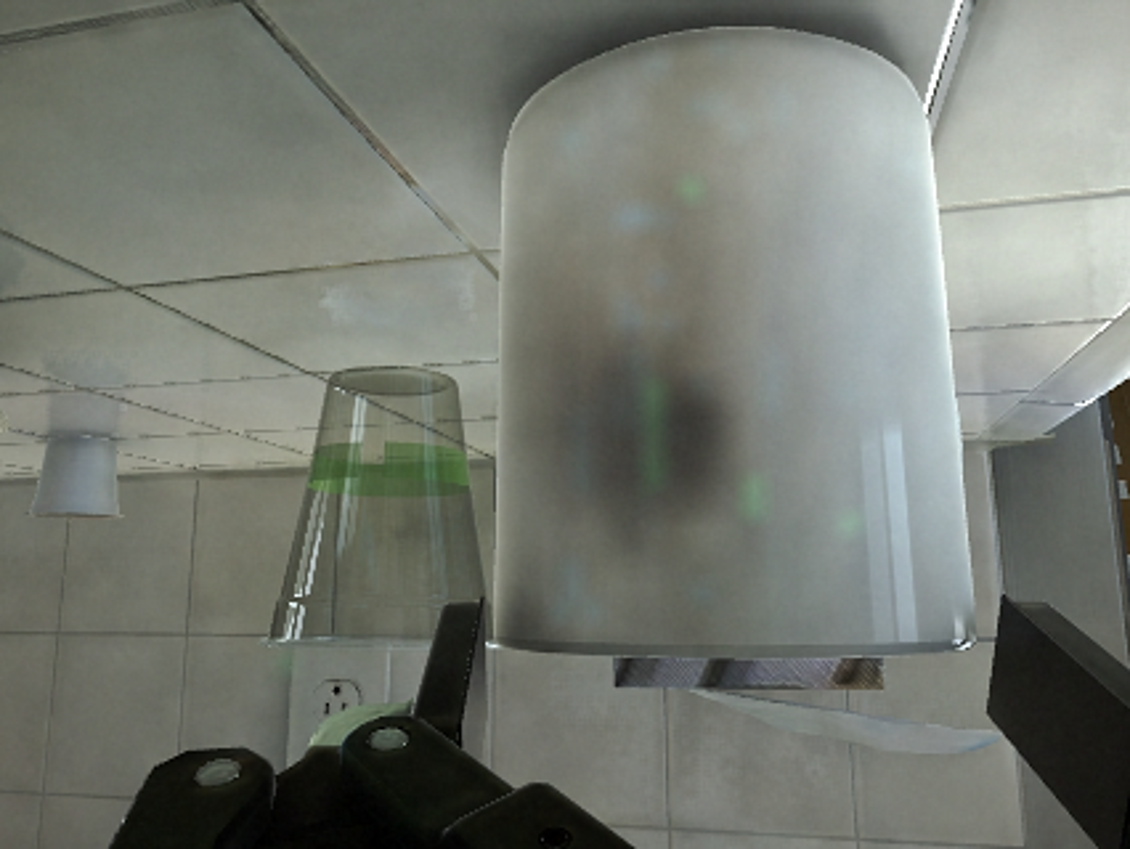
Okay, the clear plastic cup at pixel (393, 513) versus the white cup at pixel (810, 431): which one's closer to the camera?
the white cup
Planning a pinch grasp on the white cup at pixel (810, 431): how wide is it?
Looks like 75 millimetres.
